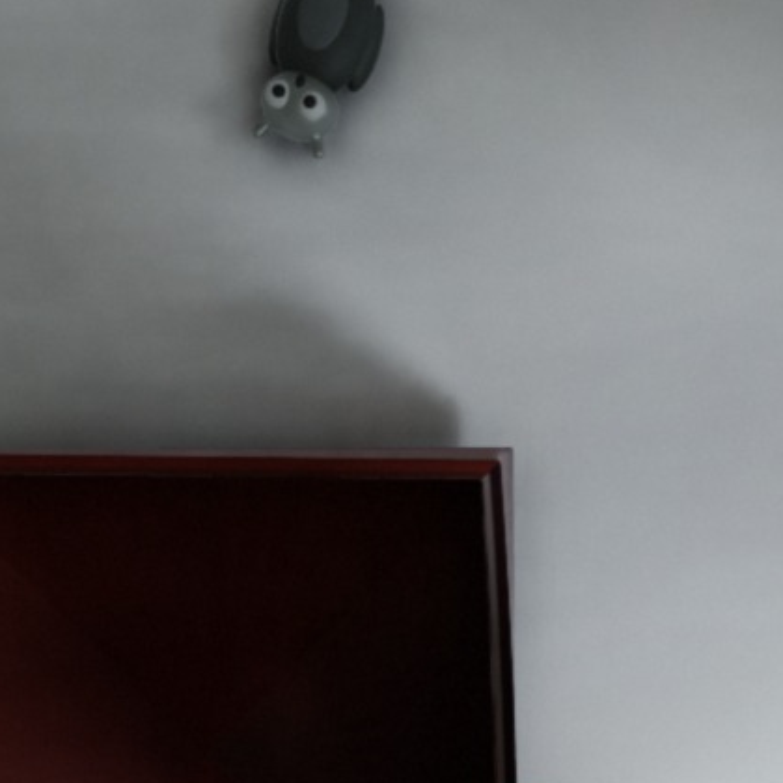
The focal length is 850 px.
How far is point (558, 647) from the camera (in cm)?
18.7
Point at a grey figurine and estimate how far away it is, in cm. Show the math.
Position in the image: (327, 8)
Endpoints: (270, 28), (376, 65)
Apparent size = √((376 − 270)² + (65 − 28)²) = 112 px
Actual size ≈ 2.3 cm
Depth = focal length × actual size / apparent size = 850 × 2.3 / 112 = 17.5 cm
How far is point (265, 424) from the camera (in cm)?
18.4
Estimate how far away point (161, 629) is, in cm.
16.6
